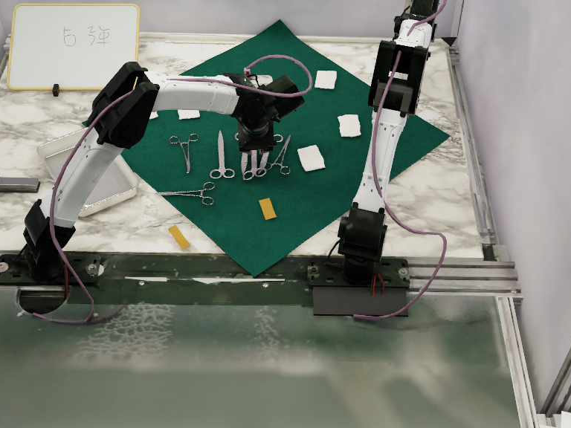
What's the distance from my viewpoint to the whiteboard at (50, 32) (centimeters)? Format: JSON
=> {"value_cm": 202}
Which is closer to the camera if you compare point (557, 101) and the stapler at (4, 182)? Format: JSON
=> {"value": "point (557, 101)"}
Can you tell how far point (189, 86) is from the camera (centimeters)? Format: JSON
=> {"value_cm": 146}
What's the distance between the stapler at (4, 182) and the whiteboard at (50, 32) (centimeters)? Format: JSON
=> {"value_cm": 47}
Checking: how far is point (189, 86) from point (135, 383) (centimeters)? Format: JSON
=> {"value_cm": 53}
